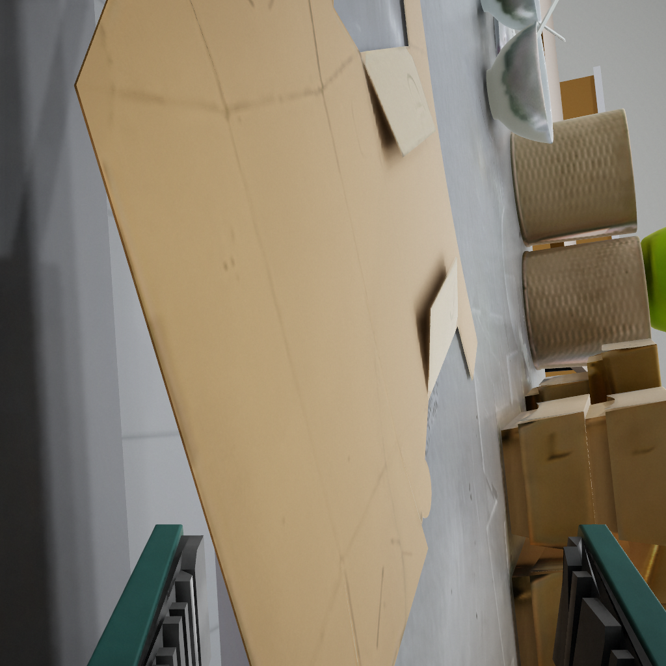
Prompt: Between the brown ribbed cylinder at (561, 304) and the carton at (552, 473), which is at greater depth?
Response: brown ribbed cylinder

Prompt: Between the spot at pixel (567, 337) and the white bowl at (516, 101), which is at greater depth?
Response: spot at pixel (567, 337)

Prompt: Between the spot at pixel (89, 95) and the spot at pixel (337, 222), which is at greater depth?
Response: spot at pixel (337, 222)

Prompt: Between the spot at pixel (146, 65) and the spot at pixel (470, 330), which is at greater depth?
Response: spot at pixel (470, 330)

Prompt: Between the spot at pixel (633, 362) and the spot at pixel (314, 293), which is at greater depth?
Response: spot at pixel (633, 362)

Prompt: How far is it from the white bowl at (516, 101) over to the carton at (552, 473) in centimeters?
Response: 30.5

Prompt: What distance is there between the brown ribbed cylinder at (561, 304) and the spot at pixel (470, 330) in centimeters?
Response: 32.4

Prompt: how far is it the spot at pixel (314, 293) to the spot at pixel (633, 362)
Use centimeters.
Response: 47.7

